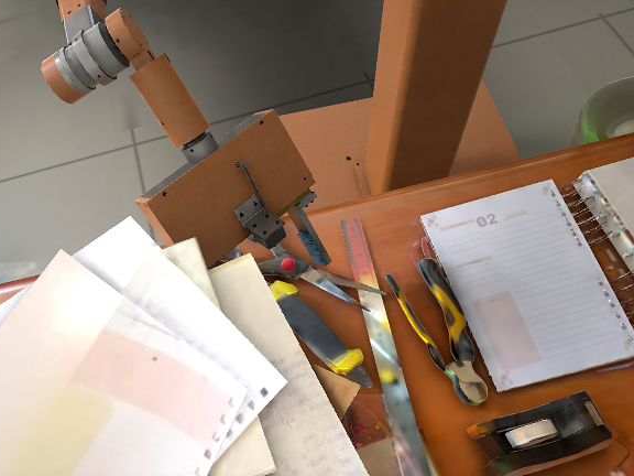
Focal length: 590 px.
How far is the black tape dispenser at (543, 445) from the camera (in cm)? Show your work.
True span ≈ 5.6 cm
Opposite edges: (532, 408), (550, 467)
Apparent span = √((550 − 532)² + (467 − 408)²) = 62 px
Depth = focal length × true span ÷ apparent span = 590 × 5.6 ÷ 62 = 53.3 cm
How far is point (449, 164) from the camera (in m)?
1.16
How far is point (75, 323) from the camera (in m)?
0.43
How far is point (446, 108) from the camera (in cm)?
100.7
